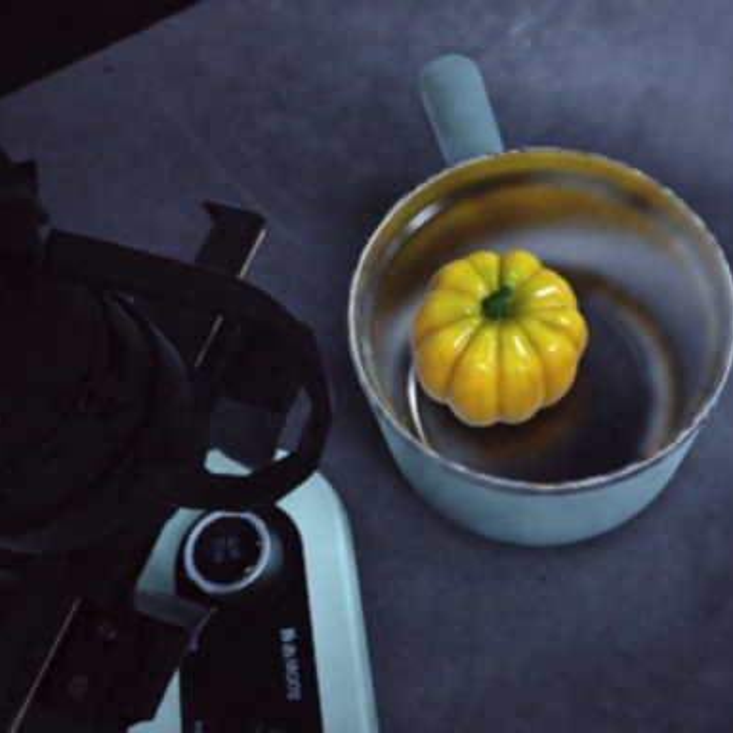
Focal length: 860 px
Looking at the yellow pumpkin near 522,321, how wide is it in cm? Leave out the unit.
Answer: 7.8
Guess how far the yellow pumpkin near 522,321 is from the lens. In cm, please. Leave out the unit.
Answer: 38.2
